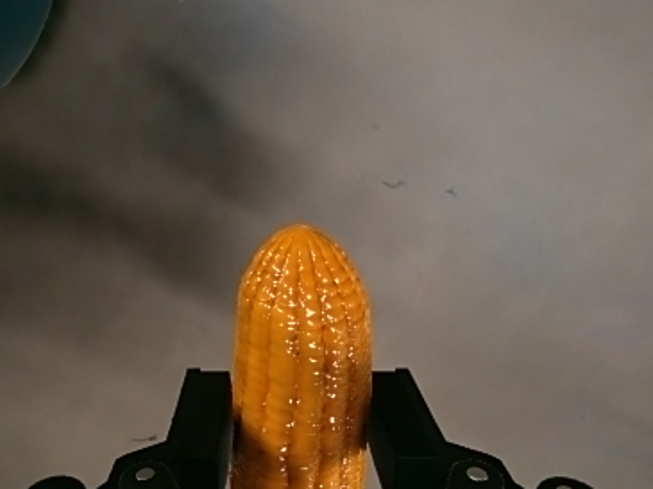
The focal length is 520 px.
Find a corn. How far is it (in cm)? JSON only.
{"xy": [283, 468], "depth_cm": 15.2}
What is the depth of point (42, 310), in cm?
35.4
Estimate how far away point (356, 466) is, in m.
0.162
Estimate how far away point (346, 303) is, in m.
0.136
